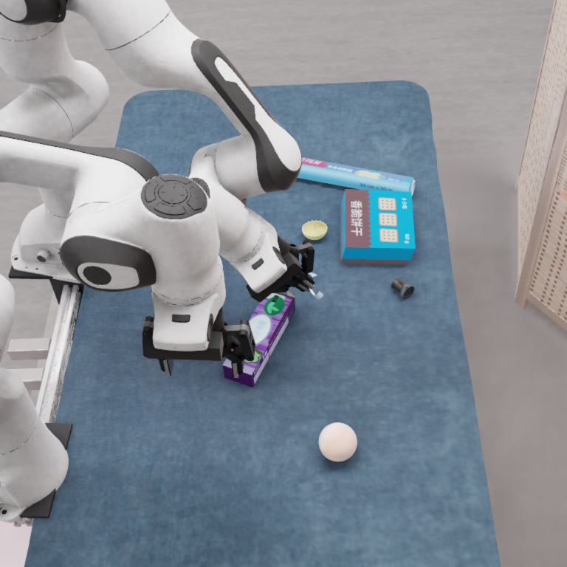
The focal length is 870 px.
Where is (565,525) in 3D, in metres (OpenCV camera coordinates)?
(0.683, 0.586, 2.115)

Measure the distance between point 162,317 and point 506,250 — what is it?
189.0 cm

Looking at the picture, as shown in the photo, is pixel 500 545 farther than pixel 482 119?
No

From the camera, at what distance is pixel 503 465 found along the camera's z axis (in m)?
2.23

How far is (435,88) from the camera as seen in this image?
128.35 inches

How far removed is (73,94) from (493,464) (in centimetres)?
140.8

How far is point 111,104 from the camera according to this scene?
10.762 ft

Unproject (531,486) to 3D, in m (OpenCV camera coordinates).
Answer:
(0.622, 0.509, 2.185)

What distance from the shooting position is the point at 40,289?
2.69 meters

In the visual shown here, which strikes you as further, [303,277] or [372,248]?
[372,248]

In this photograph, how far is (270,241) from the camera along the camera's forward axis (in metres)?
1.37

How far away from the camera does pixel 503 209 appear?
2829mm

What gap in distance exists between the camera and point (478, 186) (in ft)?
9.53

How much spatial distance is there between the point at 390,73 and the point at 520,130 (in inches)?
22.05

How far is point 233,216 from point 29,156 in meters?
0.37

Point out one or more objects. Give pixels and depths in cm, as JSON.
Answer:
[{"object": "yellow jagged-rim small cup", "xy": [319, 231], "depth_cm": 175.8}, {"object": "blue brown cracker box", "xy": [381, 212], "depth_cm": 172.1}, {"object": "ball", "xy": [336, 435], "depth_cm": 138.5}]

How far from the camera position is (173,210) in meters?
0.93

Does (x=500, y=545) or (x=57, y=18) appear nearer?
(x=57, y=18)
